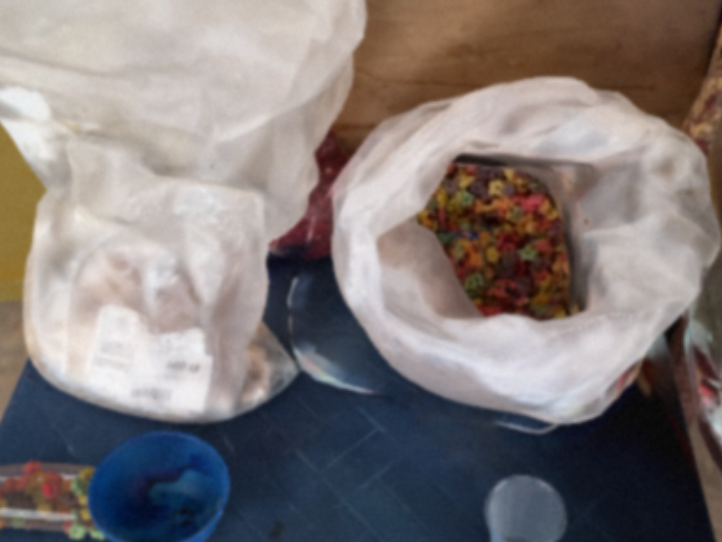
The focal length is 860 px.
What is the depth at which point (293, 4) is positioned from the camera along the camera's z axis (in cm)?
77.7

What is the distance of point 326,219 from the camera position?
102.8 centimetres

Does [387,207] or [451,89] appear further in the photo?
[451,89]

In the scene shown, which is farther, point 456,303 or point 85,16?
point 456,303

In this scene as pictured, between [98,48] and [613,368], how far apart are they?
542mm

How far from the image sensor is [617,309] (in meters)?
0.771

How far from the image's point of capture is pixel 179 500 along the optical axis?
87.1cm

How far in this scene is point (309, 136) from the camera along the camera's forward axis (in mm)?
838

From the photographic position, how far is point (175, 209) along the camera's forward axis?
0.769 m

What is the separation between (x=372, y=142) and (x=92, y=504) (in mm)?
447

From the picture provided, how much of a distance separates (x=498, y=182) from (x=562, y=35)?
0.205 metres

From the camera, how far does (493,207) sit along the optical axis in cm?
105.0

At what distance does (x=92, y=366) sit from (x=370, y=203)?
36.0 cm

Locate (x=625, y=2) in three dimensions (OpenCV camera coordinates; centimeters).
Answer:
(32.3, -32.8, 103.4)

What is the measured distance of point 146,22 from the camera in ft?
2.444

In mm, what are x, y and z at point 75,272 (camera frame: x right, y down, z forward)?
(-290, 2, 896)

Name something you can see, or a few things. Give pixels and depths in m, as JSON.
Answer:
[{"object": "blue plastic bowl", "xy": [188, 489], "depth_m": 0.876}, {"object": "clear plastic cup", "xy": [523, 500], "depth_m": 0.796}, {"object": "loose cereal", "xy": [472, 253], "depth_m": 1.015}]

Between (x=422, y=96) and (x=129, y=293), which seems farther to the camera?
(x=422, y=96)
